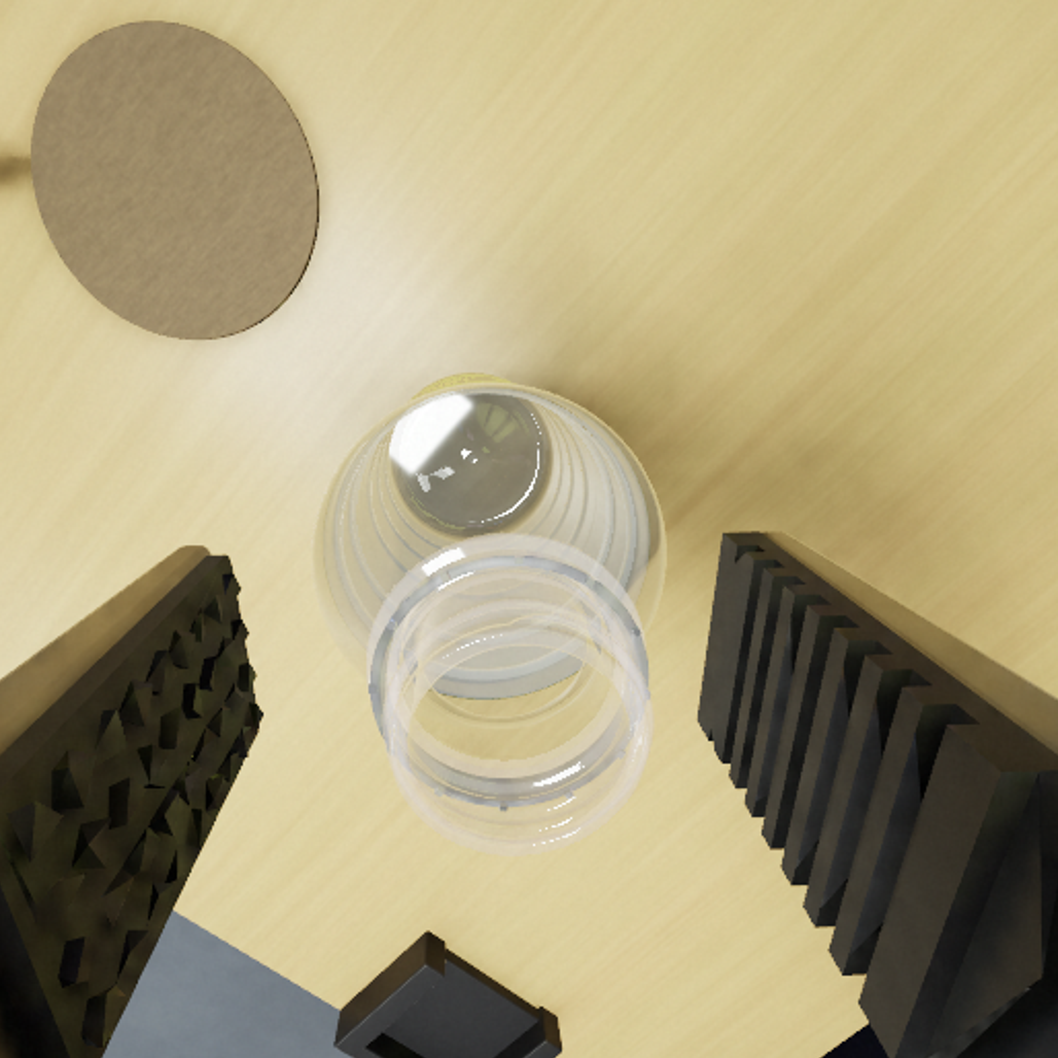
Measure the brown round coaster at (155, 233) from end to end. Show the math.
True size ≈ 10.2 cm
Endpoints: (51, 242), (298, 119)
Size in pixels = sqrt((298 - 51)^2 + (242 - 119)^2) = 276 px
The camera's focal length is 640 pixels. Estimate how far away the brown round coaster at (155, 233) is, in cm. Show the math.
Distance from the camera = focal length * true size / size in pixels = 640 * 10.2 / 276 = 23.7 cm
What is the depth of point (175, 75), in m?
0.220
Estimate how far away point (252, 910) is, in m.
0.337
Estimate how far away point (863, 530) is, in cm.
28.4
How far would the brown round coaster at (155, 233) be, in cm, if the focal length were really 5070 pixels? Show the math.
Distance from the camera = focal length * true size / size in pixels = 5070 * 10.2 / 276 = 187.4 cm
